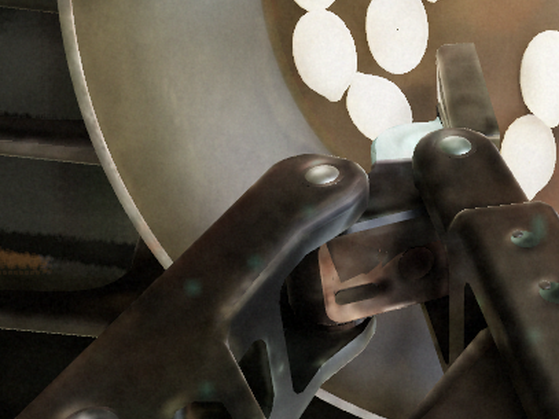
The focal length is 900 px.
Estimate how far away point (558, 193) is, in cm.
21.2
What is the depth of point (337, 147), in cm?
20.4
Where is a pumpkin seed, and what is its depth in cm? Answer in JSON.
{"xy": [547, 77], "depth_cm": 19.4}
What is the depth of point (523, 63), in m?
0.194
